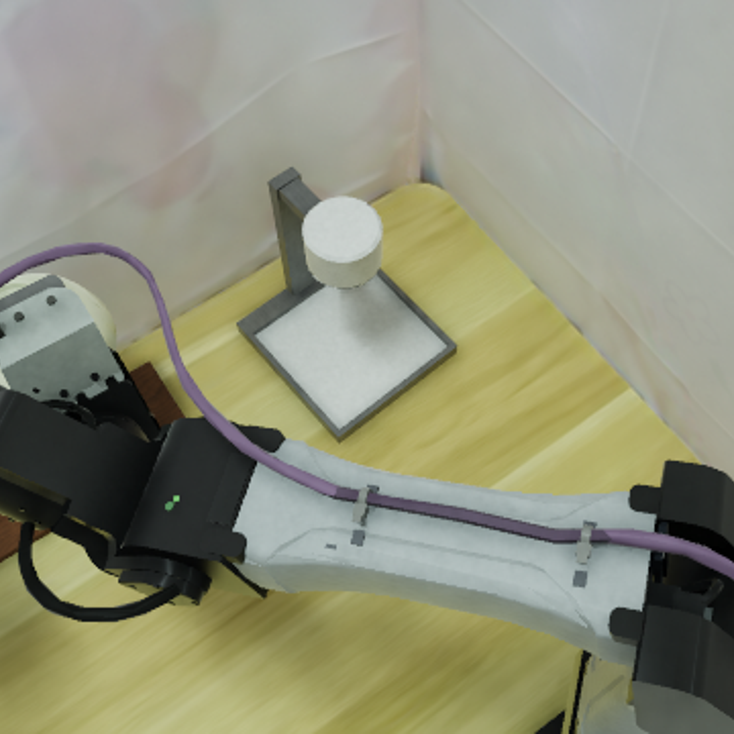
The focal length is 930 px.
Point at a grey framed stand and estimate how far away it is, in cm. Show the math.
Location: (323, 359)
Endpoints: (275, 229), (403, 394)
Size in the image = √((403 − 275)² + (394 − 229)²) = 209 px
True size ≈ 19.5 cm
Distance = focal length × true size / size in the image = 930 × 19.5 / 209 = 86.8 cm
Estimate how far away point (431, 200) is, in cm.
100.6
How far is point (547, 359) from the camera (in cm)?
92.0
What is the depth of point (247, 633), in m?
0.797
